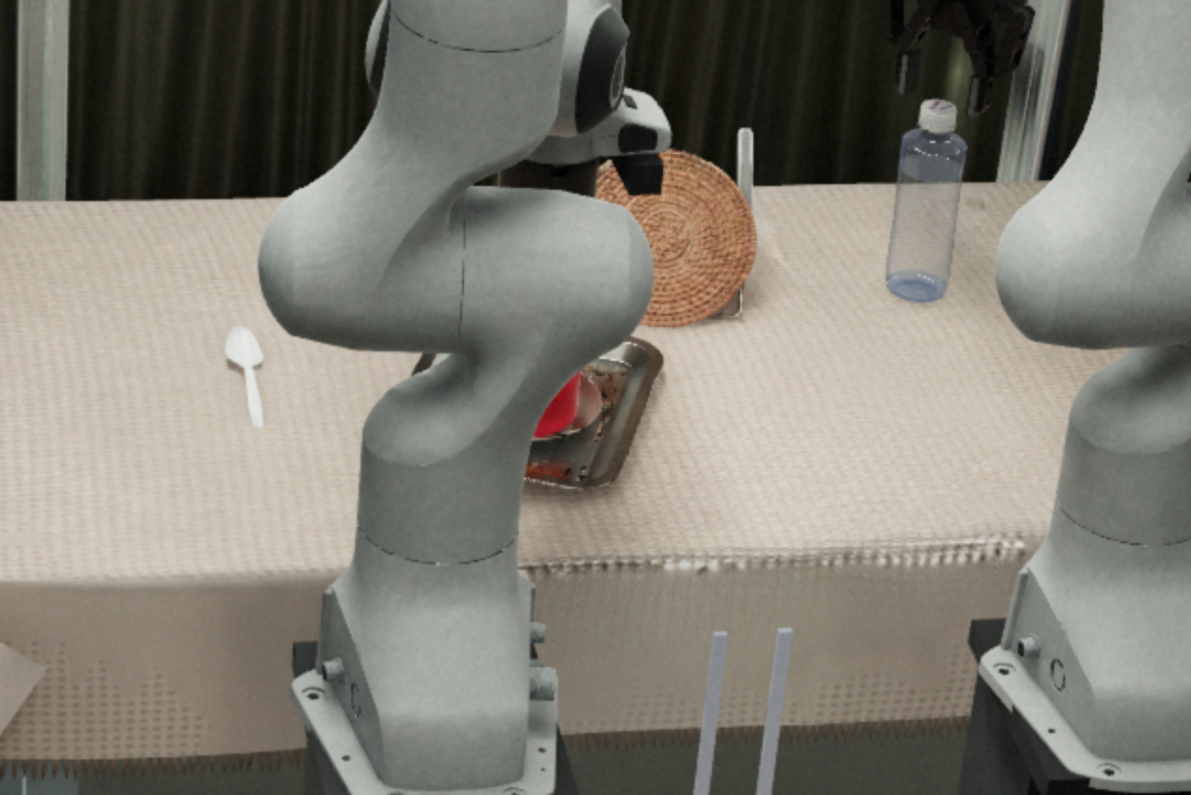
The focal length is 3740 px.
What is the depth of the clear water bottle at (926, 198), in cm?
333.9
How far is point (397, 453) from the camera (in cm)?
246.3
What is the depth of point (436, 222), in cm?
236.6
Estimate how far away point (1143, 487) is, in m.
2.586
